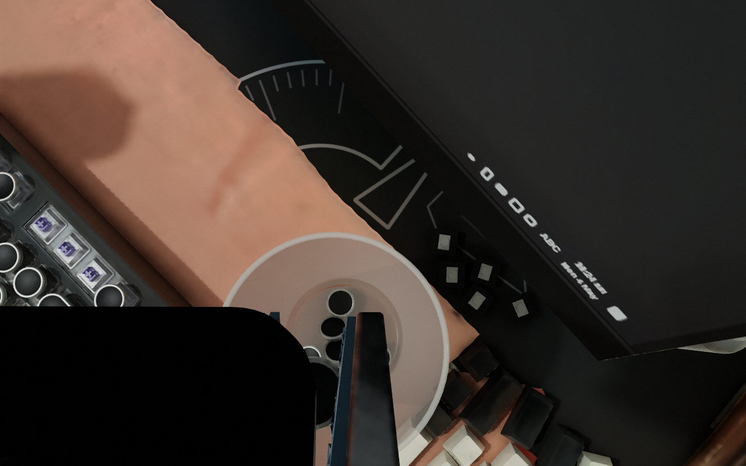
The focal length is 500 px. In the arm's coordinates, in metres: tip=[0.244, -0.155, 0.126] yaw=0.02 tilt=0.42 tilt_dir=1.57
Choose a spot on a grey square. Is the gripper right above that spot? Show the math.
Grey square: pixel (457, 273)
Where the gripper would land: (345, 328)
Error right in the image: about 0.065 m
Error up in the image: about 0.032 m
Image right, in the arm's axes = (cos(yaw), sin(yaw)) = (cos(0.02), sin(0.02)) = (1.000, 0.020)
Image up, in the arm's axes = (-sin(yaw), cos(yaw)) = (-0.020, 1.000)
Move = error right * image right + error up * image up = 0.065 * (1.000, 0.020) + 0.032 * (-0.020, 1.000) = (0.064, 0.033) m
New position = tip + move = (0.244, -0.155) + (0.064, 0.033) = (0.308, -0.122) m
Length of the move = sqrt(0.064^2 + 0.033^2) = 0.072 m
Lined up (within 0.02 m)? 0.072 >= 0.02, so no
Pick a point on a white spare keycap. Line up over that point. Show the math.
White spare keycap: pixel (462, 449)
Where the gripper would land: (345, 328)
Error right in the image: about 0.065 m
Error up in the image: about -0.065 m
Image right, in the arm's axes = (cos(yaw), sin(yaw)) = (cos(0.02), sin(0.02)) = (1.000, 0.020)
Image up, in the arm's axes = (-sin(yaw), cos(yaw)) = (-0.020, 1.000)
Move = error right * image right + error up * image up = 0.065 * (1.000, 0.020) + (-0.065) * (-0.020, 1.000) = (0.066, -0.064) m
New position = tip + move = (0.244, -0.155) + (0.066, -0.064) = (0.310, -0.219) m
Length of the move = sqrt(0.066^2 + (-0.064)^2) = 0.092 m
Lined up before moving (within 0.02 m)? 0.092 >= 0.02, so no
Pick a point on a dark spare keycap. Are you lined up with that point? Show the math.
Dark spare keycap: pixel (483, 359)
Where the gripper would land: (345, 328)
Error right in the image: about 0.078 m
Error up in the image: about -0.018 m
Image right, in the arm's axes = (cos(yaw), sin(yaw)) = (cos(0.02), sin(0.02)) = (1.000, 0.020)
Image up, in the arm's axes = (-sin(yaw), cos(yaw)) = (-0.020, 1.000)
Move = error right * image right + error up * image up = 0.078 * (1.000, 0.020) + (-0.018) * (-0.020, 1.000) = (0.078, -0.016) m
New position = tip + move = (0.244, -0.155) + (0.078, -0.016) = (0.322, -0.171) m
Length of the move = sqrt(0.078^2 + (-0.016)^2) = 0.080 m
Lined up (within 0.02 m)? 0.080 >= 0.02, so no
